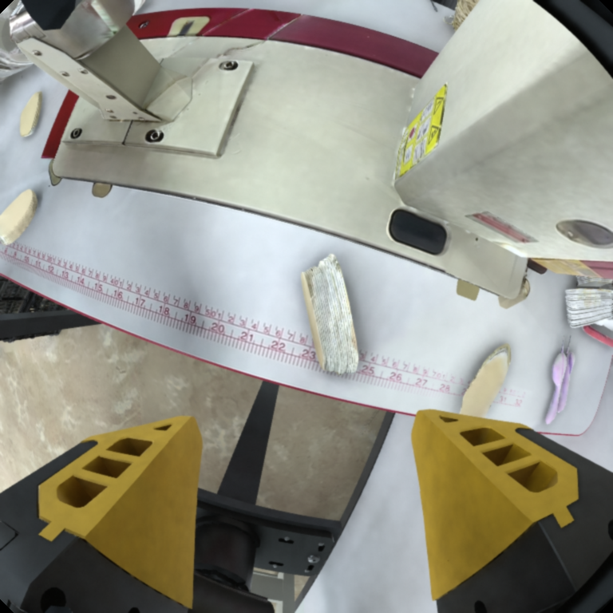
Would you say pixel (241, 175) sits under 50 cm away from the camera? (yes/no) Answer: yes
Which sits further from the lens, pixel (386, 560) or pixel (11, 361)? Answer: Pixel (11, 361) is farther.
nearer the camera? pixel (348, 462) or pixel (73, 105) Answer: pixel (73, 105)
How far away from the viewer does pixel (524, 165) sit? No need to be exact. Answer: The camera is 10 cm from pixel (524, 165).
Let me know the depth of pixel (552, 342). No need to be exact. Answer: The depth is 24 cm.
